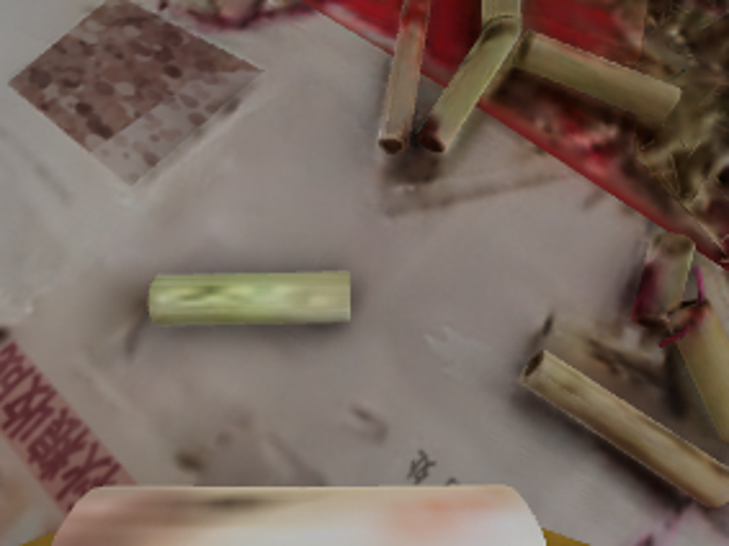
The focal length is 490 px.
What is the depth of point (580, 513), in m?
0.16
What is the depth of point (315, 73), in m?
0.21
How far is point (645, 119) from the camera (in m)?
0.20
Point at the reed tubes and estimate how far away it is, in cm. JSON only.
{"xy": [717, 356], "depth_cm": 15.5}
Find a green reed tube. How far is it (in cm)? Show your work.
Location: (269, 289)
Opposite edges: (149, 301), (349, 296)
Apparent span = sqrt((349 - 149)**2 + (301 - 296)**2) = 200 px
Actual span ~ 6.7 cm
Depth = focal length * actual span / apparent span = 490 * 6.7 / 200 = 16.4 cm
